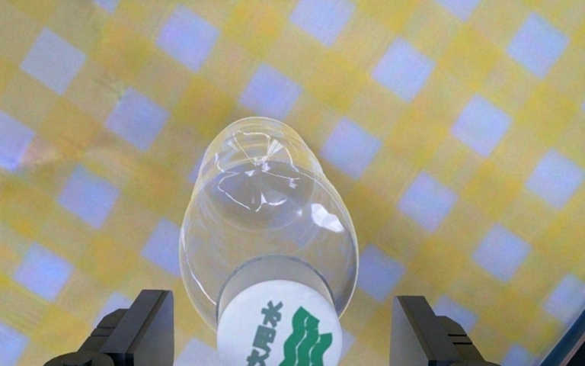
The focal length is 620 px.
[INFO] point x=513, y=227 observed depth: 36.0 cm.
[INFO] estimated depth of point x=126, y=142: 34.9 cm.
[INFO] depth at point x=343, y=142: 35.0 cm.
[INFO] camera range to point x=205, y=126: 34.7 cm.
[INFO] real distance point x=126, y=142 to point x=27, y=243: 8.4 cm.
